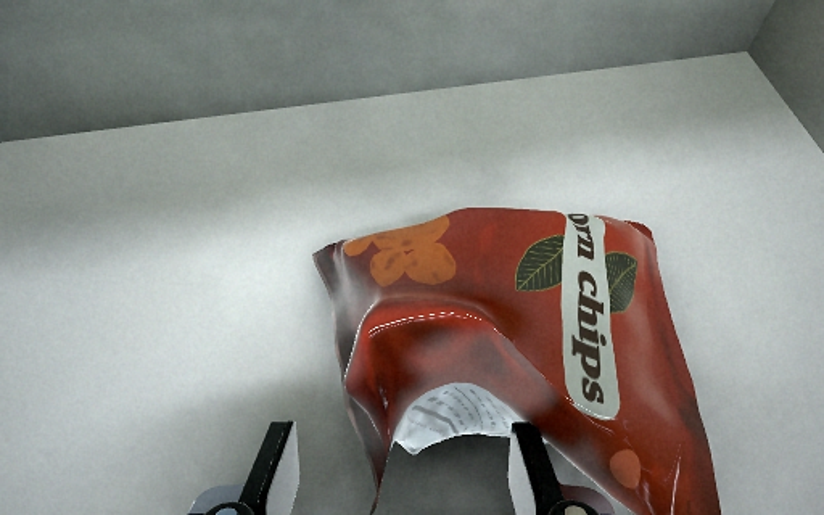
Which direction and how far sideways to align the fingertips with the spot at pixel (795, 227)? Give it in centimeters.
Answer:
Right: 18.3 centimeters
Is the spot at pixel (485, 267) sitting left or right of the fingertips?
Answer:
Right
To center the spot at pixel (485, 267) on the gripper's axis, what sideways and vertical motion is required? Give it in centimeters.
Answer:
Right: 2.7 centimeters, up: 4.3 centimeters
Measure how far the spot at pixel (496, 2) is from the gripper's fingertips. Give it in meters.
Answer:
0.217 meters
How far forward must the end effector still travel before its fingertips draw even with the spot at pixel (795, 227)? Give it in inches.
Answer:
4.4 inches
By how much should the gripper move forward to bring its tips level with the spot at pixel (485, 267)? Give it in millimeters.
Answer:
36 millimeters
